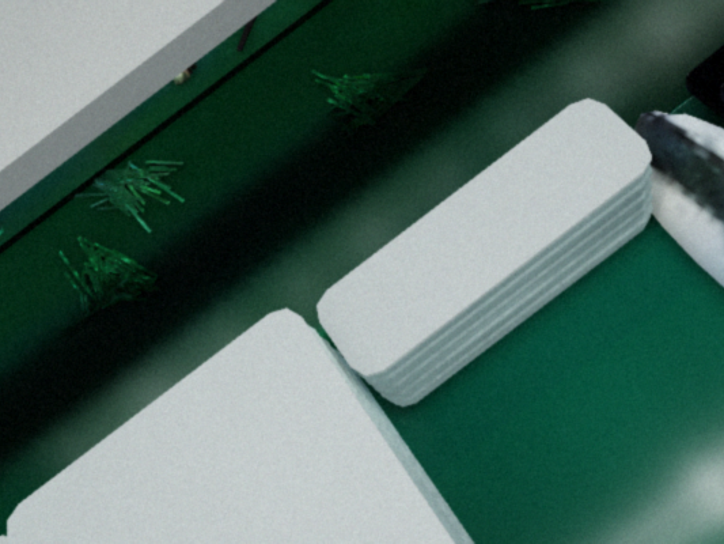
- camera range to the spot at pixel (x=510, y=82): 900 mm
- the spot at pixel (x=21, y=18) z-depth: 460 mm
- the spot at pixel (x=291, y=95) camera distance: 984 mm
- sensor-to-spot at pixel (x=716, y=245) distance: 720 mm
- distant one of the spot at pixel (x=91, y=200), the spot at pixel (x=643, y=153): the spot at pixel (x=91, y=200)
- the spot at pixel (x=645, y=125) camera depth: 771 mm
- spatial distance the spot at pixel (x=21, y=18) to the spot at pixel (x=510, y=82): 557 mm
